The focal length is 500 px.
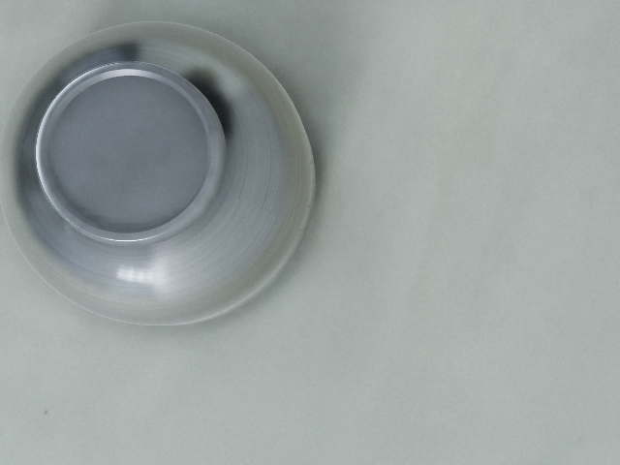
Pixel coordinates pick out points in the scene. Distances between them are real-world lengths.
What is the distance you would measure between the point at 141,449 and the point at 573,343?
21.7 cm

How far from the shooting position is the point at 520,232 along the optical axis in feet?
0.821

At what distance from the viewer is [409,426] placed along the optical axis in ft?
0.798

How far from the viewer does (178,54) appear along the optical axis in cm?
18.9

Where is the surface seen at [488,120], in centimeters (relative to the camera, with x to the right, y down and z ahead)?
(9.1, -5.7, 25.3)

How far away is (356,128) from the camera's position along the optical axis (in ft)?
0.820

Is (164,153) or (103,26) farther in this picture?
(103,26)

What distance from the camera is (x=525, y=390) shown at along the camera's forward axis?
24.6cm

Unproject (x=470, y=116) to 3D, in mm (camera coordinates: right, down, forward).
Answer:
(81, -59, 252)

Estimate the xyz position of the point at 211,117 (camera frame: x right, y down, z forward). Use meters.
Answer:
(-0.035, -0.041, 0.178)

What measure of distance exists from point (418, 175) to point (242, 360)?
0.126m

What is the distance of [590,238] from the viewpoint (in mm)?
251

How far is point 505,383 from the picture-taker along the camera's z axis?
0.807 feet

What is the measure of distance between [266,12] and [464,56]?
4.05 inches

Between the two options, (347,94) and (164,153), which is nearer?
(164,153)

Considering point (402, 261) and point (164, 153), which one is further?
point (402, 261)

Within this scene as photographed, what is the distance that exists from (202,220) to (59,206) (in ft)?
0.161

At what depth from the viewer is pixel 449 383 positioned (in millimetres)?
245

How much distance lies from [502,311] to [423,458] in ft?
0.268

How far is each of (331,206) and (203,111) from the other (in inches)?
3.55

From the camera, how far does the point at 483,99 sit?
253 mm
